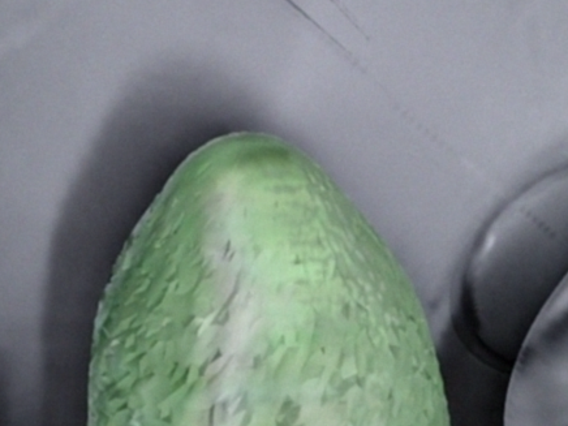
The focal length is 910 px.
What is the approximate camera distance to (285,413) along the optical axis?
81 mm

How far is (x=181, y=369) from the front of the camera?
82 millimetres

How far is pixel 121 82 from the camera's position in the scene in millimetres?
102

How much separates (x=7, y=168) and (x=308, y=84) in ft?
0.119

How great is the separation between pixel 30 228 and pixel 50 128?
14 millimetres

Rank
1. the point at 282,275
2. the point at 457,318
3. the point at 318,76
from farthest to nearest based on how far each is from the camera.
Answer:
the point at 457,318 > the point at 318,76 > the point at 282,275

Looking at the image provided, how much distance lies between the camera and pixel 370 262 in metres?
0.088

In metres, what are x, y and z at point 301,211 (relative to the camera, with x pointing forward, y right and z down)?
(0.083, 0.002, 0.000)

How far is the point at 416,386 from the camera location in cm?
9.0

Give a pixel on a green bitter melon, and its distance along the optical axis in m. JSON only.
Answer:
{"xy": [206, 353], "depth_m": 0.081}

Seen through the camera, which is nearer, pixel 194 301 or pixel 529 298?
pixel 194 301

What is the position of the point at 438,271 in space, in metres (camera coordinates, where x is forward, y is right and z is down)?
(0.126, 0.021, 0.008)

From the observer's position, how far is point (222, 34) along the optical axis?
0.332 feet

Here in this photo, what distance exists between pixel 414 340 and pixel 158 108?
0.129ft

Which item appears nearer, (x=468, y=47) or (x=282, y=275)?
(x=282, y=275)

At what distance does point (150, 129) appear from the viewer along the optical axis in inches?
4.16

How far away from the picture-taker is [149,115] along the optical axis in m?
0.105
